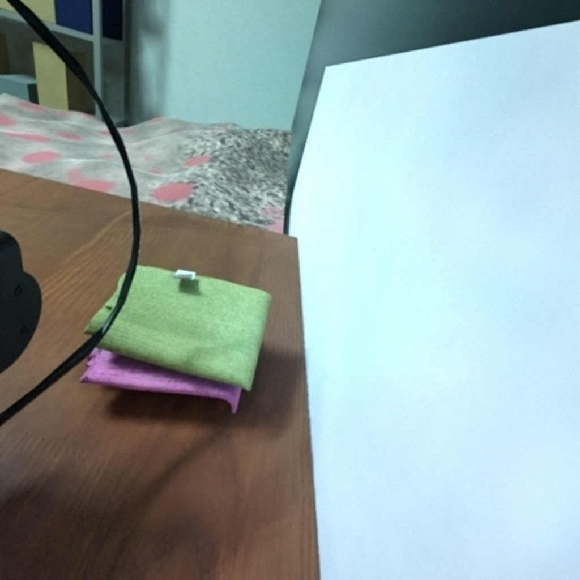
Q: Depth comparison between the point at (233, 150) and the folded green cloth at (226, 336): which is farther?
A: point at (233, 150)
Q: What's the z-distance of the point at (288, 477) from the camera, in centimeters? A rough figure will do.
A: 32
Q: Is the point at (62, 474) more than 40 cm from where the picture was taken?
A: No.
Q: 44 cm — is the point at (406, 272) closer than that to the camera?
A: Yes.
